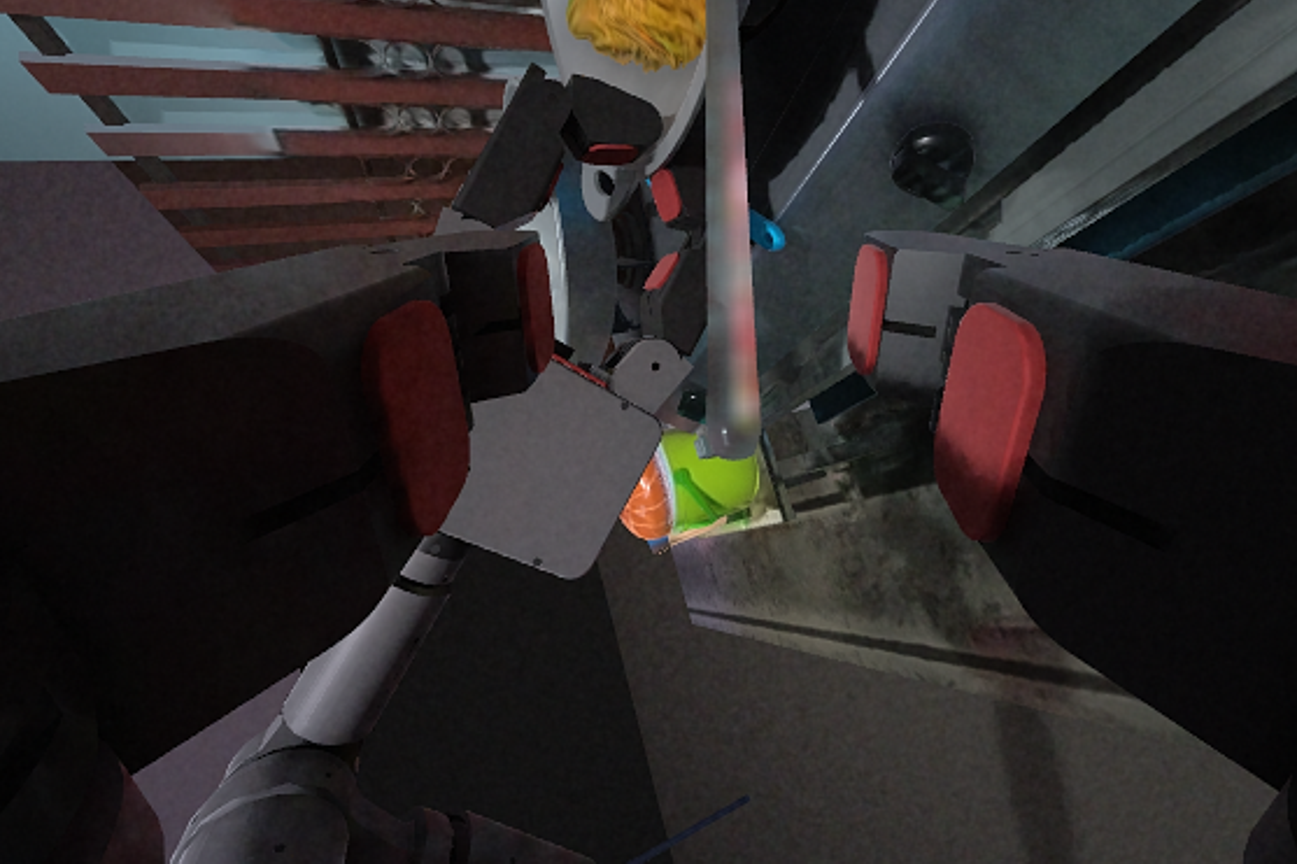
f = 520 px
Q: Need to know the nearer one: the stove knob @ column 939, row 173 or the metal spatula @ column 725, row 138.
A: the metal spatula
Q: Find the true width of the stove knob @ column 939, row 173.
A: ~1.8 inches
